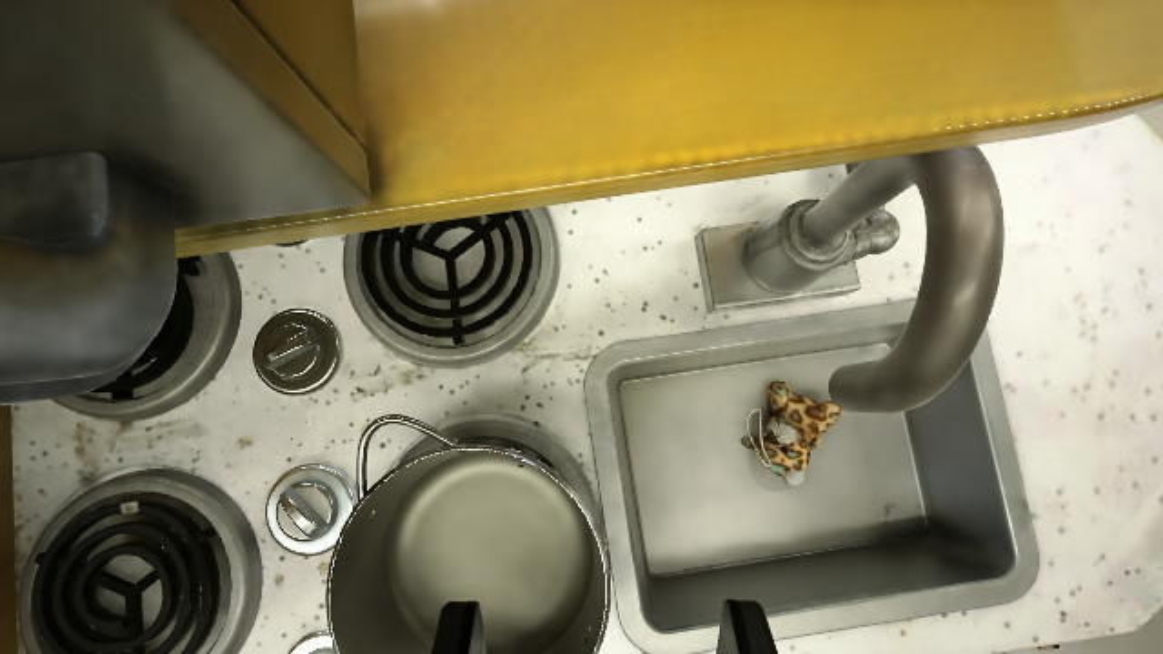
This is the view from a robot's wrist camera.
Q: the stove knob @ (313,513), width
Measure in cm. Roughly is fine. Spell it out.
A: Four centimetres
